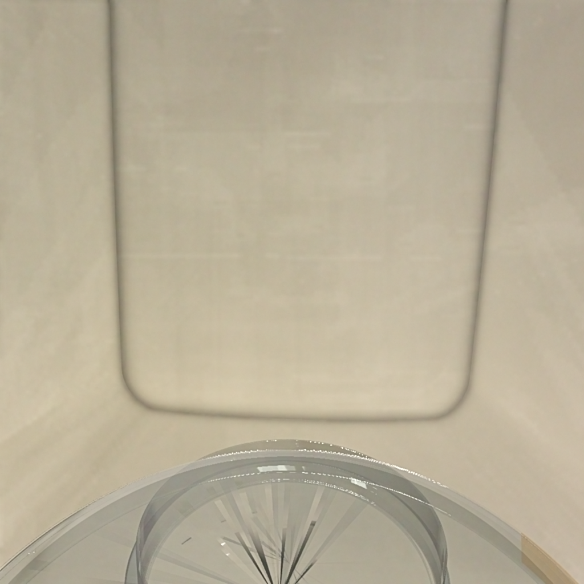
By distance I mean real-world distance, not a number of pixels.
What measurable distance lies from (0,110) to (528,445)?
241 mm

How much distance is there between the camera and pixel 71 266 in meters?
0.183

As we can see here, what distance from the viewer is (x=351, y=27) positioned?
21.1cm

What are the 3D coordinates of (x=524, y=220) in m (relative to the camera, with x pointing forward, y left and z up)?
(0.185, -0.107, 0.033)

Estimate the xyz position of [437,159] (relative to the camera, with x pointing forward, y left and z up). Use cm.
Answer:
(21.9, -7.9, 7.2)

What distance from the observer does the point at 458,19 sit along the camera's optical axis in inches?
8.25

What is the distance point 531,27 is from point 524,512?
208 mm

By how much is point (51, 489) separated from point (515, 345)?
0.206 meters

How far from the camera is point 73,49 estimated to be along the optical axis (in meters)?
0.180

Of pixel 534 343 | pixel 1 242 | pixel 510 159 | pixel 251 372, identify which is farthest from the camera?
pixel 251 372

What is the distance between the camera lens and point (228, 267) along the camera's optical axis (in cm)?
22.8

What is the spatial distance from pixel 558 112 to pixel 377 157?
0.083 metres

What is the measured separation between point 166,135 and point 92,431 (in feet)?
0.514

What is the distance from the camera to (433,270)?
0.744 feet

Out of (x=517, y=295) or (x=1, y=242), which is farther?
(x=517, y=295)

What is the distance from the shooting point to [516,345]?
0.187m

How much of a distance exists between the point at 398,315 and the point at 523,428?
0.081 meters

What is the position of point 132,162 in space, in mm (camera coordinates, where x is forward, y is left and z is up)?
(221, 88, 71)

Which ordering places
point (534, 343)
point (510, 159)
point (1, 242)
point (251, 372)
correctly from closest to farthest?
point (1, 242) → point (534, 343) → point (510, 159) → point (251, 372)

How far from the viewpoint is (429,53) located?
0.212 meters

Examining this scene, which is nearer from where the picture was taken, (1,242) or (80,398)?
(1,242)

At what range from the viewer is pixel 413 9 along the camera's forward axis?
0.209 m

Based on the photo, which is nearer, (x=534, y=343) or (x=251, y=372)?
(x=534, y=343)
